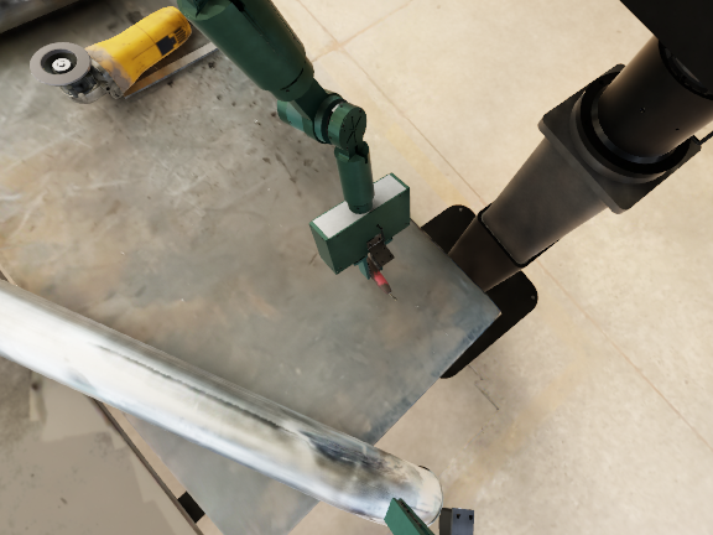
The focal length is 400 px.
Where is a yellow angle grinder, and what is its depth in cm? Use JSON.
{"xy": [53, 60], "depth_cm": 69.8}
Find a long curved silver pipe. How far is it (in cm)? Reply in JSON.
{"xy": [178, 411], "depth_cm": 57.8}
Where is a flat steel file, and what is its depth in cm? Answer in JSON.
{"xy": [155, 76], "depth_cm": 81.1}
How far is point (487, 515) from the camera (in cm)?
152.5
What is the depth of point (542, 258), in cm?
182.1
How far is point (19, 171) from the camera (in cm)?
74.3
